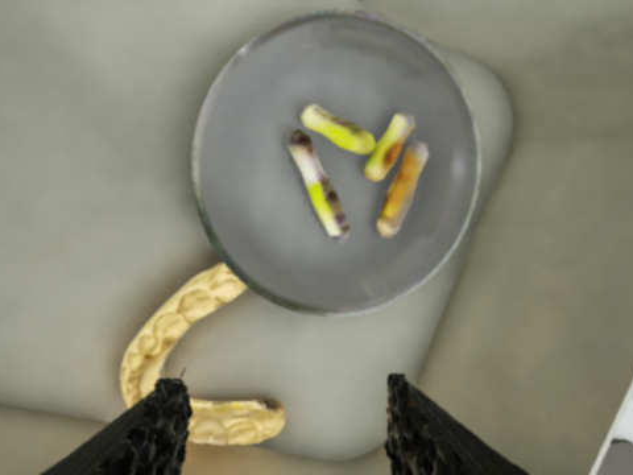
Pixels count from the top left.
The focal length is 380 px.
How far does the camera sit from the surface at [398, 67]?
129 millimeters
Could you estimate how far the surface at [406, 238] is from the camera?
145 millimeters
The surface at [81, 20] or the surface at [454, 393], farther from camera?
the surface at [454, 393]
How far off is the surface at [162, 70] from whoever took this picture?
125 millimeters
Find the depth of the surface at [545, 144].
144 millimeters
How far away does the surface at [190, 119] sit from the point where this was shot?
129 millimeters
